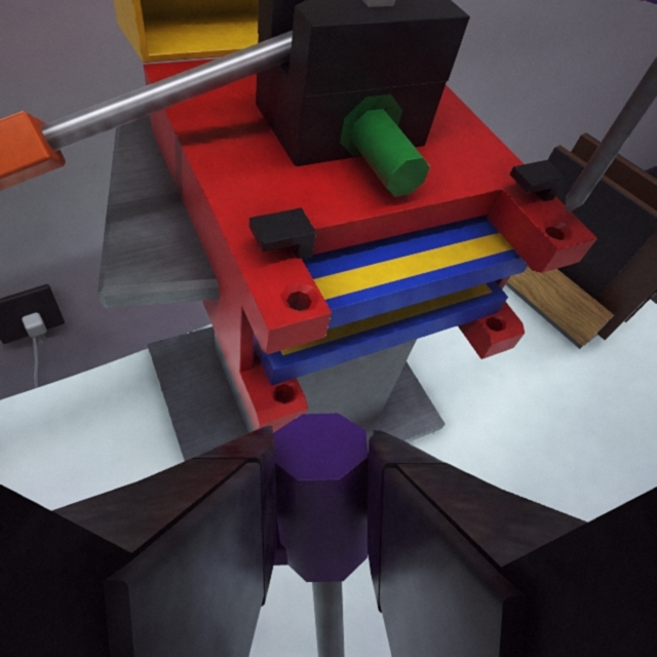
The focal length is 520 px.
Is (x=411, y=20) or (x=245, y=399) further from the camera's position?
(x=245, y=399)

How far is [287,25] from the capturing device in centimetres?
18.3

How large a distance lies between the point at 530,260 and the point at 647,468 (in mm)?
284

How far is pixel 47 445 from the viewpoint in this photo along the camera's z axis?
34.1 centimetres

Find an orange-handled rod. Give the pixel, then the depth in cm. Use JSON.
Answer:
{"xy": [32, 153], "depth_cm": 16.5}

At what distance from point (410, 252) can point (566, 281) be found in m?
0.295

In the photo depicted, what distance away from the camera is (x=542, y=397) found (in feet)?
1.385

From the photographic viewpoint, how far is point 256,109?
21.7 cm

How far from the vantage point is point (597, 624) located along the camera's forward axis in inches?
1.15

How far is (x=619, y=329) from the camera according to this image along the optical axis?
0.481m

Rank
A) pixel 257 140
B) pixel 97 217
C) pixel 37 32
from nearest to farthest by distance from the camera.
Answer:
pixel 257 140
pixel 37 32
pixel 97 217

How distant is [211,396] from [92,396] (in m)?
0.083

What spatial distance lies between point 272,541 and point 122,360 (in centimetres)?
33.6

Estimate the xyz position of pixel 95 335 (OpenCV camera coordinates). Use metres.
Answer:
(-0.390, 0.011, 0.878)

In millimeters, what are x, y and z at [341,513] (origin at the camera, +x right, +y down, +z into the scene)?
(2, 30, 85)

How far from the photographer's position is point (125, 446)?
348 mm

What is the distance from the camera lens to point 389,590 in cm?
7.0

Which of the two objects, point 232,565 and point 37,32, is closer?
point 232,565

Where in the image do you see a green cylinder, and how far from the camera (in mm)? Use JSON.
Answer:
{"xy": [376, 149], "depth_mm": 185}
